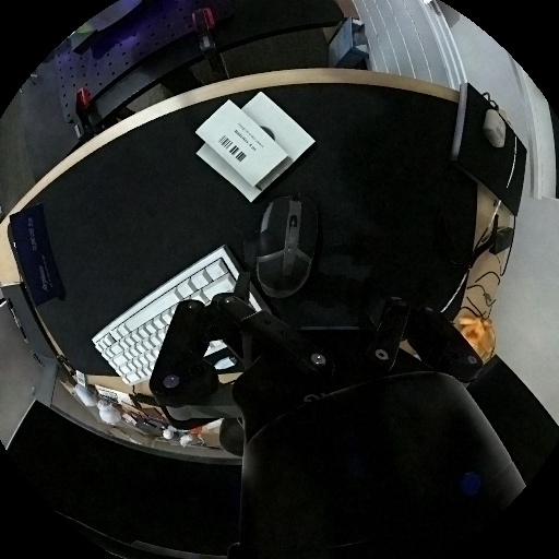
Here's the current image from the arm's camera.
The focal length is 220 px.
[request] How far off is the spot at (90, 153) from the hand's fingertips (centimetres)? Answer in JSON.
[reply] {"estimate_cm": 33.1}
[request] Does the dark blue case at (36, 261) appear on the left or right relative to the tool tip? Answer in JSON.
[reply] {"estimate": "left"}
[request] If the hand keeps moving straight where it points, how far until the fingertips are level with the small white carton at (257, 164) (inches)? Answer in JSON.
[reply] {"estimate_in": 2.9}
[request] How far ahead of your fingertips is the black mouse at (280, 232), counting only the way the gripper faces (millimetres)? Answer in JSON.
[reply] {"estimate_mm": 68}
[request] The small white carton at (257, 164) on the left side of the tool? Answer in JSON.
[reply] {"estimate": true}
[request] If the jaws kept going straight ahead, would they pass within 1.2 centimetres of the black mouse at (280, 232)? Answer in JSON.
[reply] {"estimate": false}
